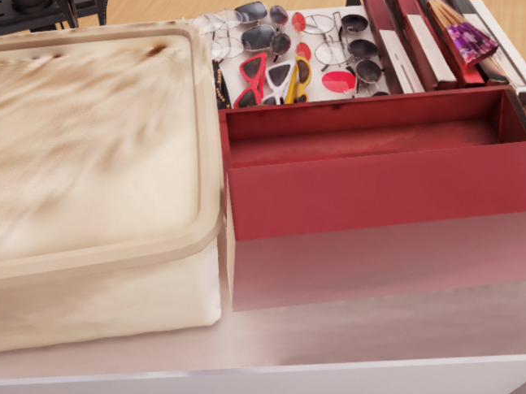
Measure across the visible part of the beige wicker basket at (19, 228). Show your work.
Actual size ~ 27.1 cm
Opposite edges: (8, 35), (37, 346)
Size in the image = sqrt((37 - 8)**2 + (346 - 35)**2) = 312 px
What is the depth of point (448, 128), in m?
0.65
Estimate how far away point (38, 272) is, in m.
0.27
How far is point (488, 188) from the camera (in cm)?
28.9
